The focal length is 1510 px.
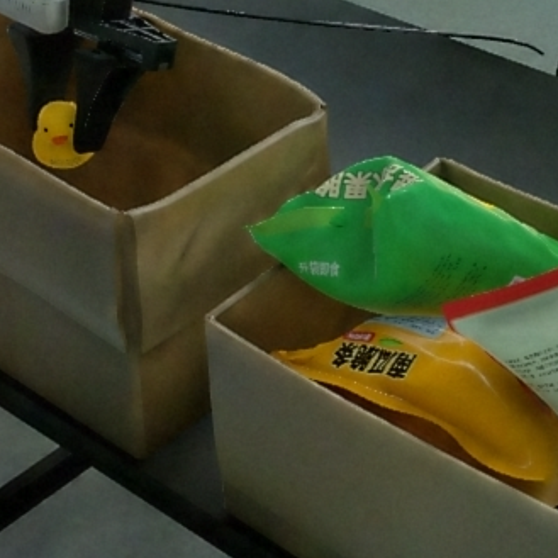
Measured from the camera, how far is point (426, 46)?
136.5cm

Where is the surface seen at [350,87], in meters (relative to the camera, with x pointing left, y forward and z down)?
(-0.062, 1.302, -0.166)

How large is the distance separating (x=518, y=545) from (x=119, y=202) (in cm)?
49.4

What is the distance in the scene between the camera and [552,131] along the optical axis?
124.1 cm

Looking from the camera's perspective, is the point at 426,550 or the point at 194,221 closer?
the point at 426,550

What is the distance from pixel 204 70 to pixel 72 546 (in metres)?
0.966

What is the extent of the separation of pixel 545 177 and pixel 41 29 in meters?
0.472

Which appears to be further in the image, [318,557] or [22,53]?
[22,53]

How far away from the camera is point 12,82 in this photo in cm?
107.5

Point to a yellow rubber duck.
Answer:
(61,155)

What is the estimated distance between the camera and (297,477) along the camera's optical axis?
31.54 inches

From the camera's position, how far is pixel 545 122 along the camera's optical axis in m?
1.252

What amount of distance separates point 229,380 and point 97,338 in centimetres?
11.6

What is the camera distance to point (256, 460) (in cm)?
82.1

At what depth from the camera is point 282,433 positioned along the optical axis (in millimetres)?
791

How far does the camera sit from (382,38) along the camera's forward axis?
137.9 centimetres

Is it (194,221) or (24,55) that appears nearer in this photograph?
(194,221)

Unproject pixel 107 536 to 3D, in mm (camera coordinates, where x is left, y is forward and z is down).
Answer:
(205, 1820, 308)
